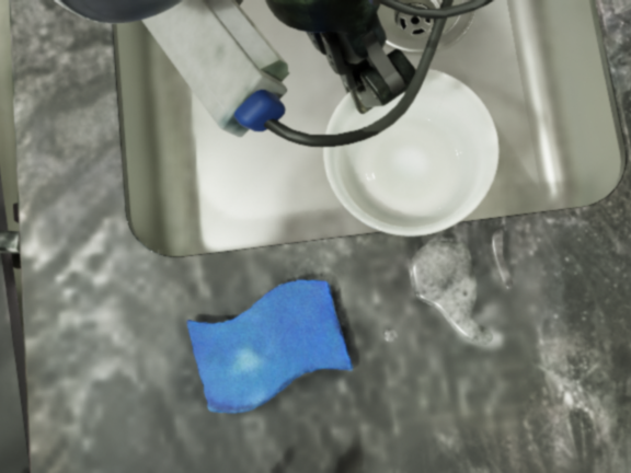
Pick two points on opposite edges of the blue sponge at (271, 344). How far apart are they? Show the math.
Physical size ≈ 10.9 cm
Endpoints: (199, 372), (338, 319)
Size in pixels = √((338 − 199)² + (372 − 319)²) = 149 px
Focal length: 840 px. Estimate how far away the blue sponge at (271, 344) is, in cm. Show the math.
Distance = focal length × physical size / size in pixels = 840 × 10.9 / 149 = 61.4 cm
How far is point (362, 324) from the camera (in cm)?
63.7
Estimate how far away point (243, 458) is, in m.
0.62
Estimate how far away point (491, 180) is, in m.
0.56
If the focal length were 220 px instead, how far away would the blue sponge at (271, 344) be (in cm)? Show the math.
Distance = focal length × physical size / size in pixels = 220 × 10.9 / 149 = 16.1 cm
